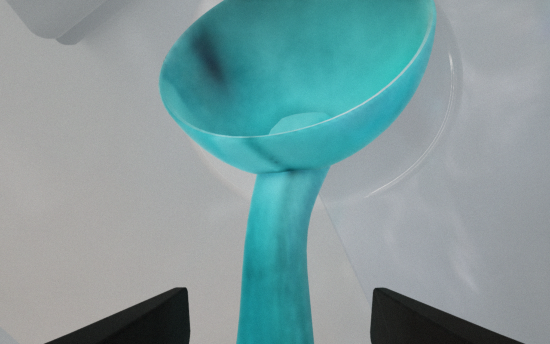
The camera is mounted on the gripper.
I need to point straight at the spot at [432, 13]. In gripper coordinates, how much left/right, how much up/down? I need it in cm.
right 4.6 cm and up 7.7 cm
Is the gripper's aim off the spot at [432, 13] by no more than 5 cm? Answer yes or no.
no
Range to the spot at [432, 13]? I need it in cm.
approx. 8.5 cm
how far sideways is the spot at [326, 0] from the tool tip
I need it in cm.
right 2.2 cm
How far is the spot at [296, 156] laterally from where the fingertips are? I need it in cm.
right 0.5 cm
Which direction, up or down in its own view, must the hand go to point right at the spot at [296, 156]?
up
